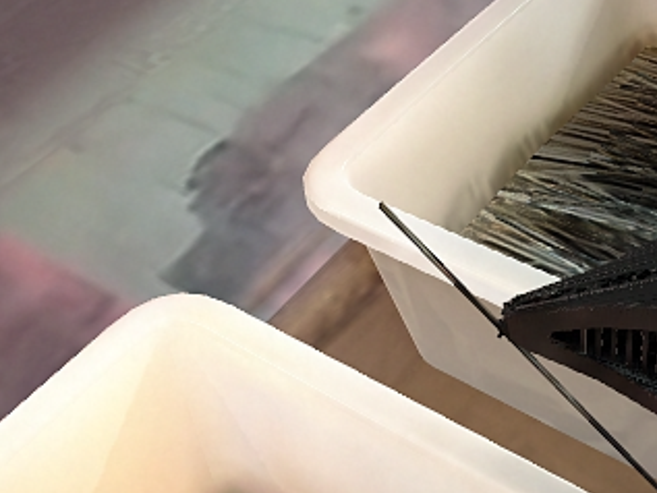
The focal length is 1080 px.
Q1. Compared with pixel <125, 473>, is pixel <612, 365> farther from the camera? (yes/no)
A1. no

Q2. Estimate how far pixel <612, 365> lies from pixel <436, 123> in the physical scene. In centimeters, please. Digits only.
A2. 22.6

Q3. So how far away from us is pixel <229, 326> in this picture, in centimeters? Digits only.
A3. 44.0

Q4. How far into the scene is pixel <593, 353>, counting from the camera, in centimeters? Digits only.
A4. 35.0

